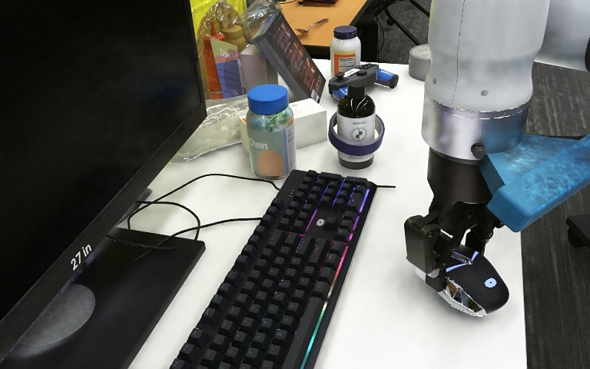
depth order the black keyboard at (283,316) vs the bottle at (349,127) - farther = the bottle
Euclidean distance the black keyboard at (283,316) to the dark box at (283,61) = 21.2 inches
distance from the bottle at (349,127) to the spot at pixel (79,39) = 16.4 inches
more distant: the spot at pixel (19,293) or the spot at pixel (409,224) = the spot at pixel (409,224)
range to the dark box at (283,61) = 36.7 inches
